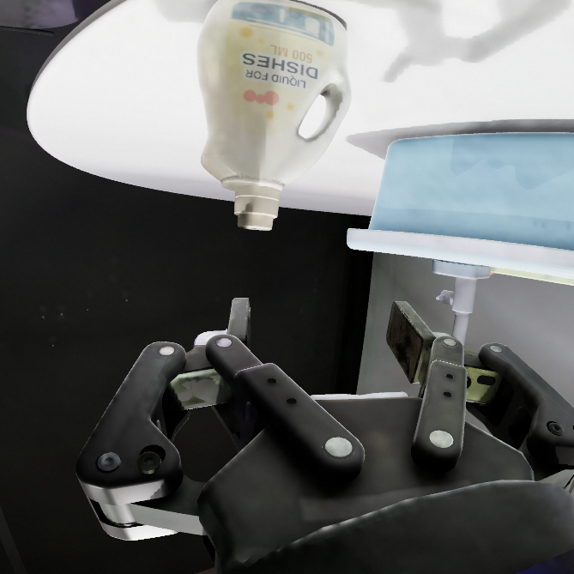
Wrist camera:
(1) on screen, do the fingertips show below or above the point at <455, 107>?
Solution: below
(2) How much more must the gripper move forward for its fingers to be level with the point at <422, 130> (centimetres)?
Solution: 12.0 cm
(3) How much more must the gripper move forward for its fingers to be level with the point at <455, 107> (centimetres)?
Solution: 6.7 cm
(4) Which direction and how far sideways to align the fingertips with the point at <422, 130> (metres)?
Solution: right 0.098 m
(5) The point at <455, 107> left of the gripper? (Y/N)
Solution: N
